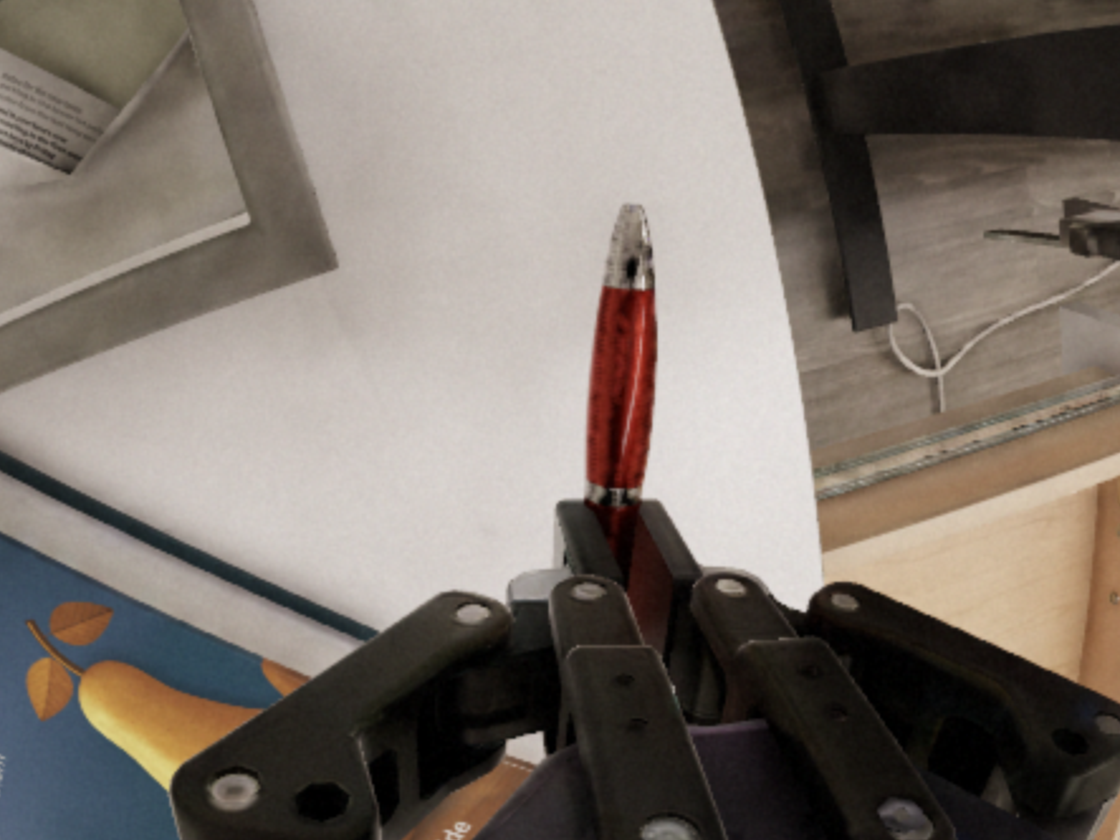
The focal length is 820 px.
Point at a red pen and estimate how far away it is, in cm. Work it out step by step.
Pixel: (615, 469)
Opposite edges: (587, 395), (654, 400)
Size in pixels = √((654 - 587)² + (400 - 395)²) = 67 px
Real size ≈ 1.3 cm
Depth = focal length × real size / size in pixels = 820 × 1.3 / 67 = 15.9 cm
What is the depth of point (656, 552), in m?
0.14
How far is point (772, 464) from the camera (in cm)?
23.4
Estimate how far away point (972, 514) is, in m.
0.32
